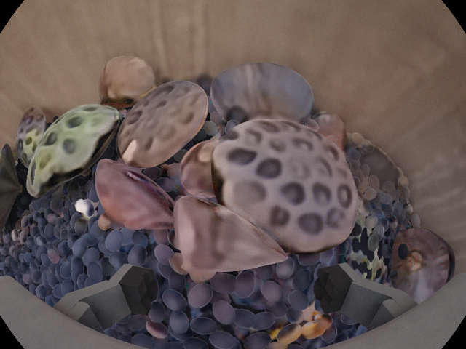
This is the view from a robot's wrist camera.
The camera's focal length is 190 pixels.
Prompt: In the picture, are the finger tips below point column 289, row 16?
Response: yes

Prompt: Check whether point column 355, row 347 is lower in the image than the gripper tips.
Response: yes

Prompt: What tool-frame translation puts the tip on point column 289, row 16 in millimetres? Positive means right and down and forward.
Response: [+41, -167, +47]

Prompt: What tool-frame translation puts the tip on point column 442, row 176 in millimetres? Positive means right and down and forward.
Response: [+198, -46, +26]

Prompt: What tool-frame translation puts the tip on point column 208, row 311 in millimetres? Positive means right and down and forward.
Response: [-15, +29, +6]

